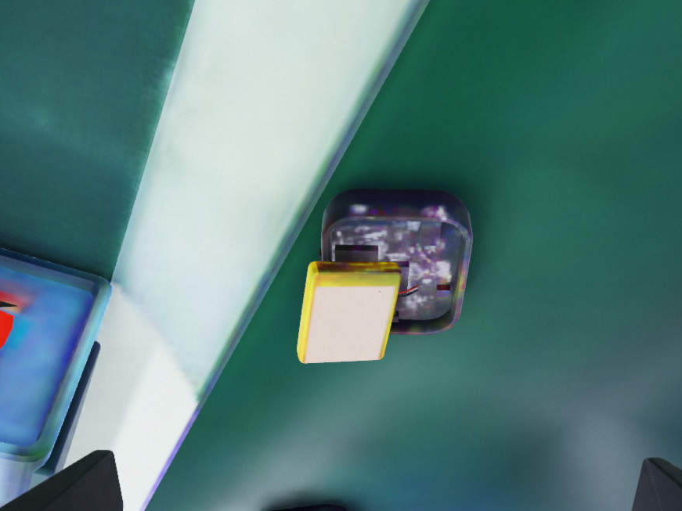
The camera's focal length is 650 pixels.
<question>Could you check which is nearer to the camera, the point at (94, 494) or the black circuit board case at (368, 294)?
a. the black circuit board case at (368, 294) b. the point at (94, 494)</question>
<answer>b</answer>
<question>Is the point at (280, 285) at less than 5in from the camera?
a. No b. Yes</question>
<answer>a</answer>
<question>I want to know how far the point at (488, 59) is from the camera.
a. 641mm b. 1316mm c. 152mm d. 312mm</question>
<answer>c</answer>
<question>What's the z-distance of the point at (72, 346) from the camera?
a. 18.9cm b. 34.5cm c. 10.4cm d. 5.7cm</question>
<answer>a</answer>
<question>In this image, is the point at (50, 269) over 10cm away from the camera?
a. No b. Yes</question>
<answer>b</answer>
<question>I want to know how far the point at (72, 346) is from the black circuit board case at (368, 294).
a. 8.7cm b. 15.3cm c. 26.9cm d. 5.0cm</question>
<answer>a</answer>
